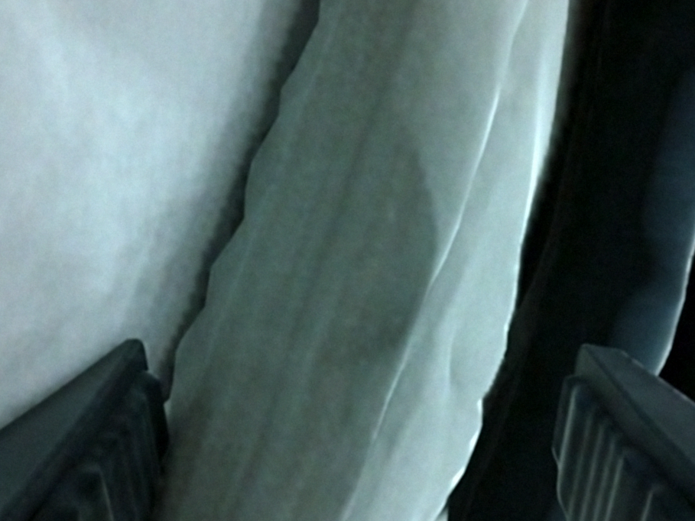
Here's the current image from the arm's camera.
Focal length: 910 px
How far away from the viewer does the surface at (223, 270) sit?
It's about 9.4 centimetres away.
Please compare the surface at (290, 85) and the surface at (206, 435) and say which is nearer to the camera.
The surface at (206, 435), I think.
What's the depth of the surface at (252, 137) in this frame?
10.0 centimetres.
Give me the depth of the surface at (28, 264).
That's 6.1 centimetres.
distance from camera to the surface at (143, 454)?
About 7.6 centimetres from the camera.
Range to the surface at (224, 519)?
I'd estimate 7.6 centimetres.
